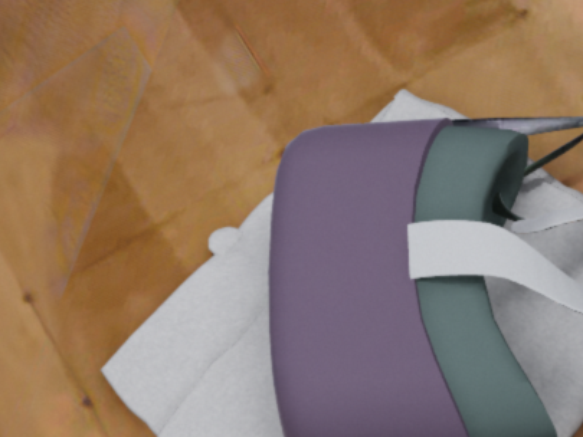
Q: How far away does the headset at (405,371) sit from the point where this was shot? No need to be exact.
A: 0.53 meters.
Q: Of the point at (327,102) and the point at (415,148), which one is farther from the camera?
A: The point at (327,102).
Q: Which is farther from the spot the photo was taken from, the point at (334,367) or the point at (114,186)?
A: The point at (114,186).
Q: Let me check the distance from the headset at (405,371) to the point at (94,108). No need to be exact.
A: 0.29 meters.
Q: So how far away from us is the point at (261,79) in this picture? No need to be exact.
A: 0.73 meters.
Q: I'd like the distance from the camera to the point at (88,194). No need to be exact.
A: 0.71 meters.
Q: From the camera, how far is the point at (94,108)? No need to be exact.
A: 0.73 meters.
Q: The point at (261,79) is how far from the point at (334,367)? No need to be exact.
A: 0.24 meters.
